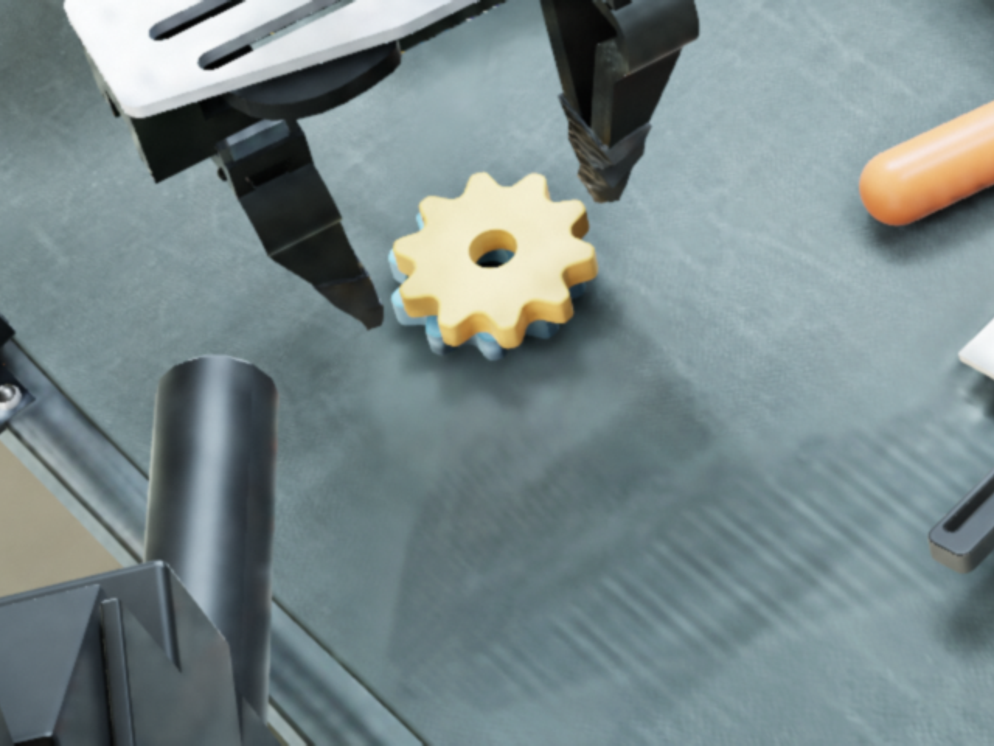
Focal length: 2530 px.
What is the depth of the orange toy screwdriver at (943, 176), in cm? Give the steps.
Actual size: about 2.0 cm
Opposite edges: (924, 133), (955, 201)
Size in the image = sqrt((955 - 924)^2 + (201 - 133)^2) = 75 px
Depth = focal length * actual size / size in the image = 2530 * 2.0 / 75 = 67.5 cm
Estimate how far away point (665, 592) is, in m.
0.615
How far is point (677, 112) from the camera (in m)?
0.704
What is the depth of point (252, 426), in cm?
47.5
